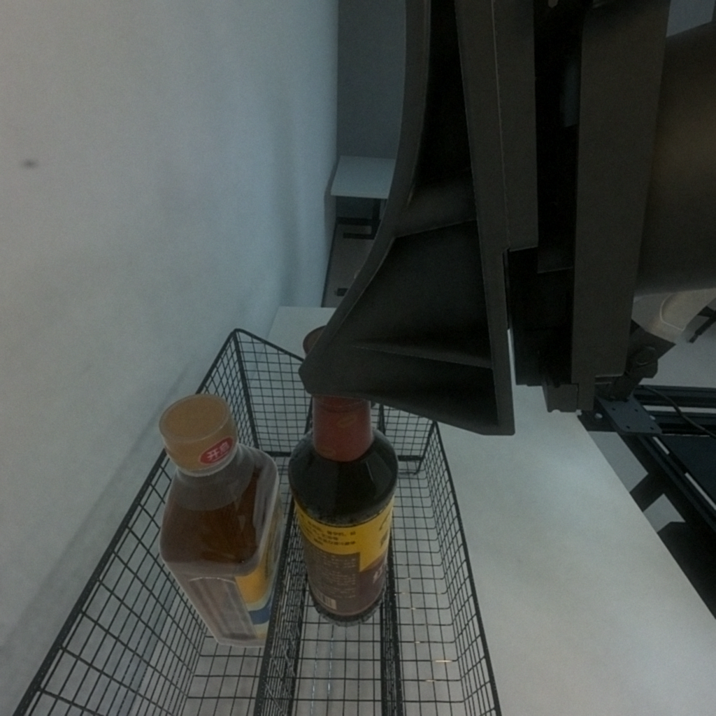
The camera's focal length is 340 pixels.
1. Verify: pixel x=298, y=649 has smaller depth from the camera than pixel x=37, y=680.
No.
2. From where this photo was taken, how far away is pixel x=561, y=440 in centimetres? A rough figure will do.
56
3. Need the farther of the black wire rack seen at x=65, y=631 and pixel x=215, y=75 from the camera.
pixel x=215, y=75
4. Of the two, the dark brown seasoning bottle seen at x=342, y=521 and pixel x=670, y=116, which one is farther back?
dark brown seasoning bottle seen at x=342, y=521
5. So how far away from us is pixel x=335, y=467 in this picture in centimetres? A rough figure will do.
17
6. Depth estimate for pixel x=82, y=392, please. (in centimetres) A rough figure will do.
22
